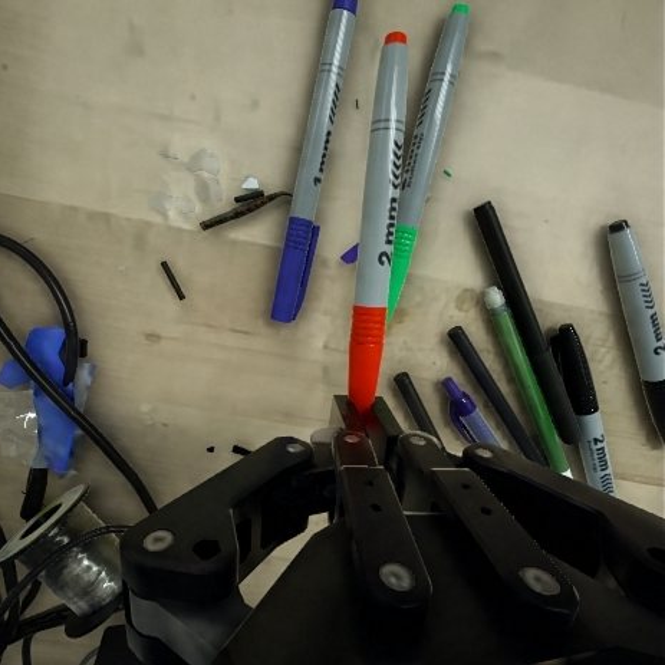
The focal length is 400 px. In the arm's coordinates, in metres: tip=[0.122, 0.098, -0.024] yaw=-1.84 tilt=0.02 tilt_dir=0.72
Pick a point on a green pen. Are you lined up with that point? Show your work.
Green pen: at (549, 445)
Going straight down, the gripper lands at: (341, 379)
Error right in the picture: about 0.118 m
Error up in the picture: about -0.030 m
Picture right, in the arm's axes = (cos(yaw), sin(yaw)) = (cos(-1.84), sin(-1.84)) = (-0.266, -0.964)
Picture up, in the arm's axes = (-sin(yaw), cos(yaw)) = (0.964, -0.266)
Move = error right * picture right + error up * picture up = 0.118 * (-0.266, -0.964) + (-0.030) * (0.964, -0.266) = (-0.060, -0.106) m
Target = tip + move = (0.122, 0.098) + (-0.060, -0.106) = (0.062, -0.008) m
Length of the move = sqrt((-0.060)^2 + (-0.106)^2) = 0.122 m
Lined up (within 0.02 m)? 0.122 >= 0.02, so no
